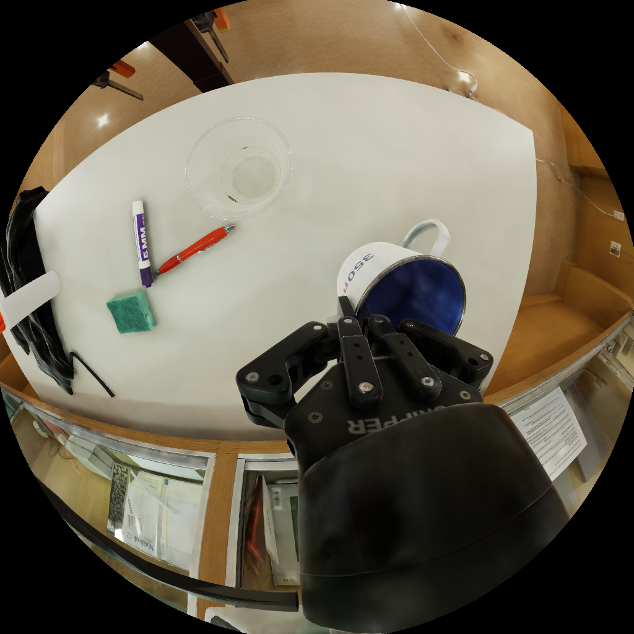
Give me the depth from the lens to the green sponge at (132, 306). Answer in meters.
Roughly 0.253 m from the viewpoint.

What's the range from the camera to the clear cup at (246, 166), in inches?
Approximately 8.0 in.

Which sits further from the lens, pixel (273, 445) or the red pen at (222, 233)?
Pixel (273, 445) is further.

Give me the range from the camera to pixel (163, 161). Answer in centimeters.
It's roughly 18.4 cm from the lens.

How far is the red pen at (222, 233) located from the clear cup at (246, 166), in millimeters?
Best guess: 82 mm.

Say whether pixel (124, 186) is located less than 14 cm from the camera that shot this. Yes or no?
No.

